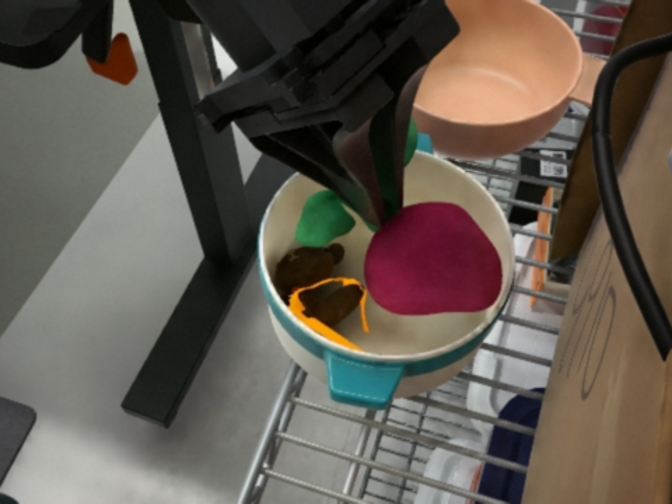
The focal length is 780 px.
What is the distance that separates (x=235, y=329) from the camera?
1.264 meters

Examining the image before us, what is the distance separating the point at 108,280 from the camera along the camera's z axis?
1325 mm

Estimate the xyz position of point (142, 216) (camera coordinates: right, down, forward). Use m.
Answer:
(-0.353, -0.065, 1.402)

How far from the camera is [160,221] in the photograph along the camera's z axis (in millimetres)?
1393

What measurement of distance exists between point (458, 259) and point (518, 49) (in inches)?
8.53

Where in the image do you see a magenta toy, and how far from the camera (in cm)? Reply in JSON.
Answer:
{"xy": [427, 256], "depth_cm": 35.9}

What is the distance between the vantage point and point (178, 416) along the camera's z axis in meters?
1.181

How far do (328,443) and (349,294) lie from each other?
79.7cm

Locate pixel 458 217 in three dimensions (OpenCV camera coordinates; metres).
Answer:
(0.058, -0.016, 0.371)

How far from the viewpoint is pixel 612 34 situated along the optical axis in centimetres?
106.9

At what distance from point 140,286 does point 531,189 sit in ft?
2.171

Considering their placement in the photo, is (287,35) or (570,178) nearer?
(287,35)

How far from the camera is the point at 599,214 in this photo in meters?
0.390

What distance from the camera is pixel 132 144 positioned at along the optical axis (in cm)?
150.3

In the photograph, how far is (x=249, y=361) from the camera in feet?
4.036

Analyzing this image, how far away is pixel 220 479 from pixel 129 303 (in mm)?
350

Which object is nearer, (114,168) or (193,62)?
(193,62)

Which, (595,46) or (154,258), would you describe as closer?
(595,46)
